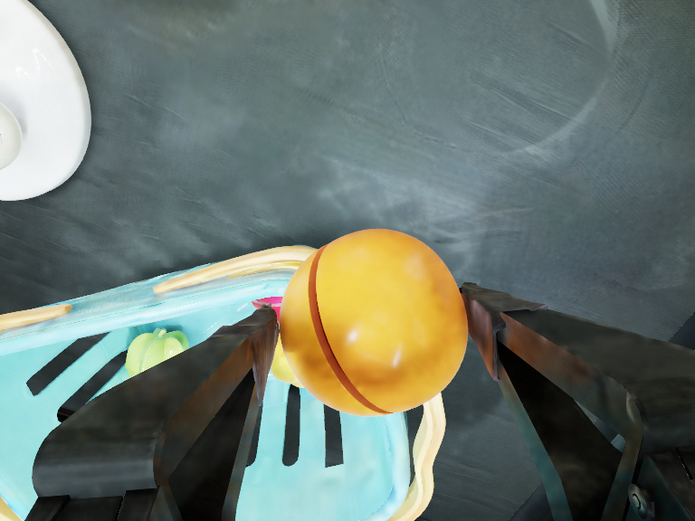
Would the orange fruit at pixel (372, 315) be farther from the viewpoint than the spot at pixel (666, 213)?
No

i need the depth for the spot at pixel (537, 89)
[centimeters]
The spot at pixel (537, 89) sits about 28.3 centimeters away.

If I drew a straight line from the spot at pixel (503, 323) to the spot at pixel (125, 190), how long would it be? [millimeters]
About 290 millimeters apart.

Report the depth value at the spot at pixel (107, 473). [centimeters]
The spot at pixel (107, 473) sits about 7.2 centimeters away.

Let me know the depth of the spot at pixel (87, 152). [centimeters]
The depth is 30.9 centimeters.

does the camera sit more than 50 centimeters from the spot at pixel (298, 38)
No

